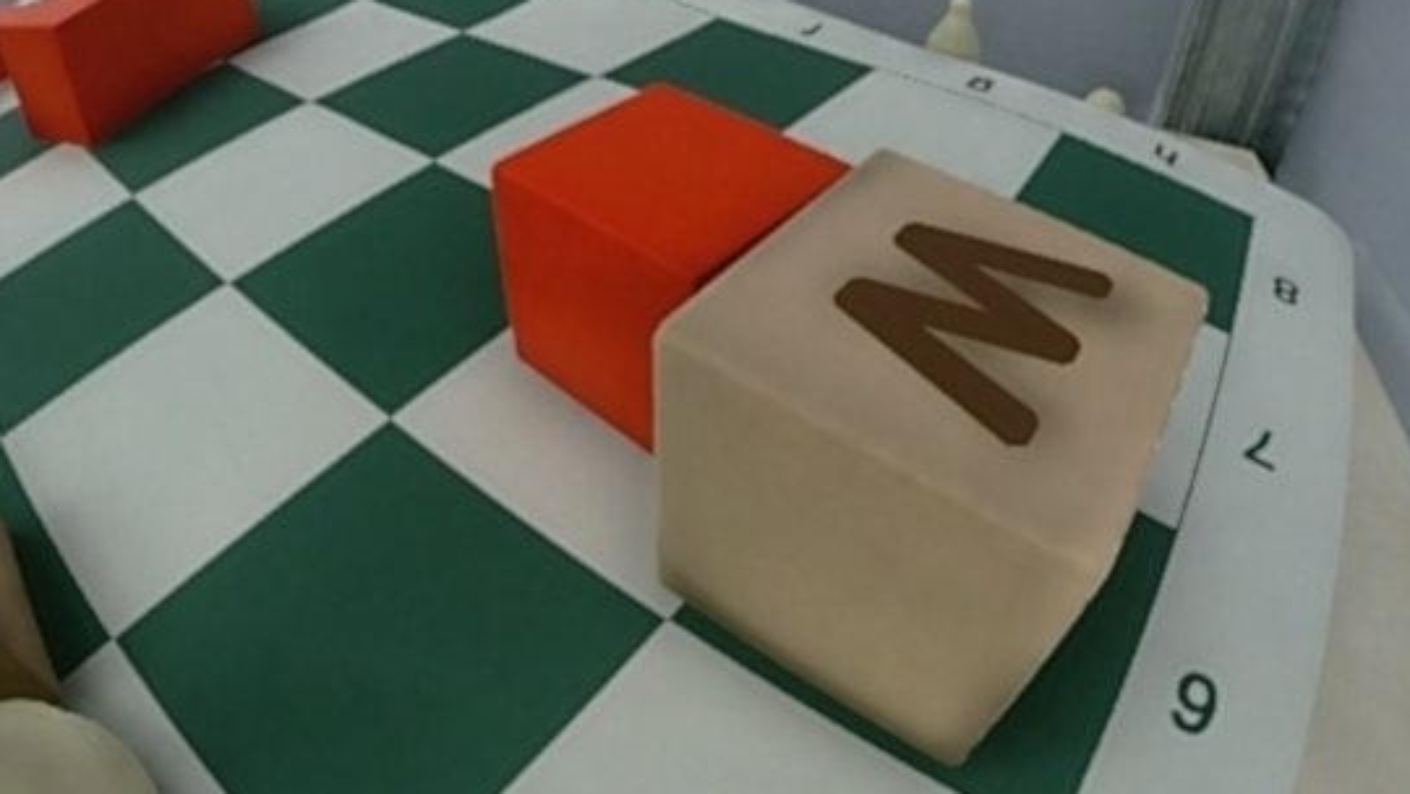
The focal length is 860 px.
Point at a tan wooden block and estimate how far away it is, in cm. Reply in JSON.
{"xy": [907, 393], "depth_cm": 4.9}
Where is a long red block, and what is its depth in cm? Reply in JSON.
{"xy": [137, 61], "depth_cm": 13.4}
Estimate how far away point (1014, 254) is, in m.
0.060
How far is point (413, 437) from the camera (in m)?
0.084
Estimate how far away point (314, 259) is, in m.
0.106
